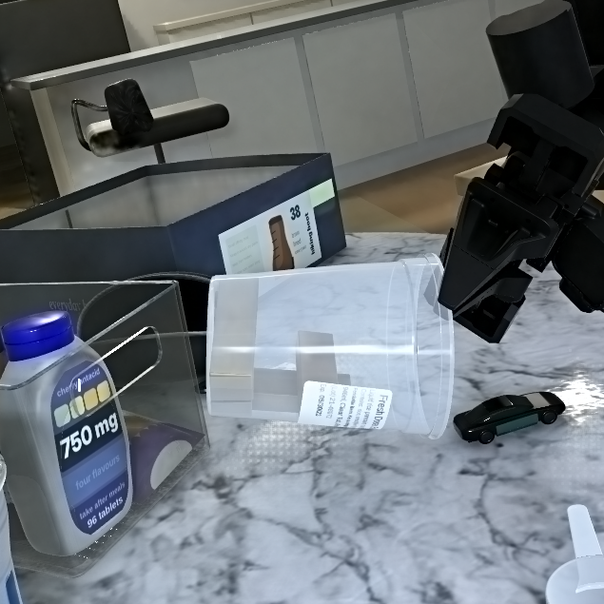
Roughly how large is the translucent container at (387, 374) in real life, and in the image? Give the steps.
True span ≈ 13.9 cm
Opposite edges: (206, 346), (453, 346)
Span in pixels = 453 − 206 = 247 px
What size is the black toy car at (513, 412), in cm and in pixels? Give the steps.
True span ≈ 7.3 cm
Opposite edges: (456, 431), (560, 398)
Span in pixels = √((560 − 456)² + (431 − 398)²) = 109 px
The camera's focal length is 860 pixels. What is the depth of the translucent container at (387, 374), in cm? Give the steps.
Depth = focal length × true span / span in pixels = 860 × 13.9 / 247 = 48.4 cm
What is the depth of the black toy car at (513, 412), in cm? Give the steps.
Depth = focal length × true span / span in pixels = 860 × 7.3 / 109 = 57.6 cm
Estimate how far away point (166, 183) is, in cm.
114.4
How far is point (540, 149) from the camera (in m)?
0.49
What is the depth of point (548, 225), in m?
0.50
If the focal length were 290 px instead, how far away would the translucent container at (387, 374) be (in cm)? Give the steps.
Depth = focal length × true span / span in pixels = 290 × 13.9 / 247 = 16.3 cm
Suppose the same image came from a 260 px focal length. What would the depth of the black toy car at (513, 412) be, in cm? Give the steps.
Depth = focal length × true span / span in pixels = 260 × 7.3 / 109 = 17.4 cm
